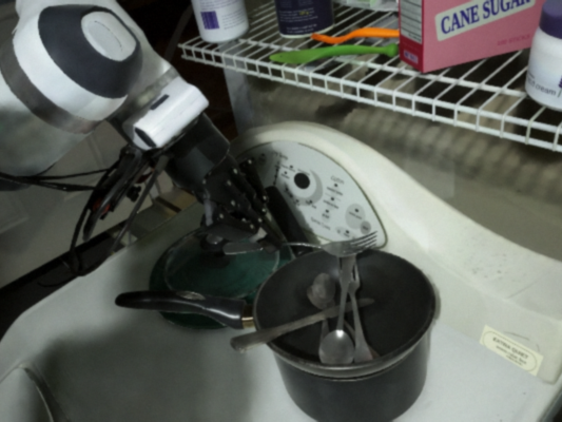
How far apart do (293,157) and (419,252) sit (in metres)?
0.266

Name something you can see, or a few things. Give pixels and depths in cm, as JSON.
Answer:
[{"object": "green plastic utensil", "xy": [346, 50], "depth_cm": 65.7}, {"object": "white jar", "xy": [554, 82], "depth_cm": 47.3}, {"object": "silver fork", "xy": [329, 247], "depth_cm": 58.5}, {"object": "metal spoon", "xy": [344, 350], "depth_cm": 55.3}]

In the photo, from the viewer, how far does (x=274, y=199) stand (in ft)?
2.429

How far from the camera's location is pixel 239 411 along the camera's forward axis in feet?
2.080

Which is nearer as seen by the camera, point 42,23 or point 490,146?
point 42,23

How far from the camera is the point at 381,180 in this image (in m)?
0.749

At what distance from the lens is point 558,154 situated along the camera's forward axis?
2.720 feet

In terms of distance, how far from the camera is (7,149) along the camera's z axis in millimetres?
412

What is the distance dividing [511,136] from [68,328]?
2.234ft

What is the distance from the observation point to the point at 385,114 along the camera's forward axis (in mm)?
1039

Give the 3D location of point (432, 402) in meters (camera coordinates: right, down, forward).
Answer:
(0.180, 0.227, 0.603)

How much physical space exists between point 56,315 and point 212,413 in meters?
0.337

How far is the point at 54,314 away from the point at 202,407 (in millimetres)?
327

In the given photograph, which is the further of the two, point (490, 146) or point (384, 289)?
point (490, 146)

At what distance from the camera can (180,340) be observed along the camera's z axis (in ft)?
2.424

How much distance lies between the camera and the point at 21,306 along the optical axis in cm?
218.3

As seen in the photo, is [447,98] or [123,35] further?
[447,98]

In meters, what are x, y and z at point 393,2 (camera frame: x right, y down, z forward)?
(0.176, -0.326, 0.793)
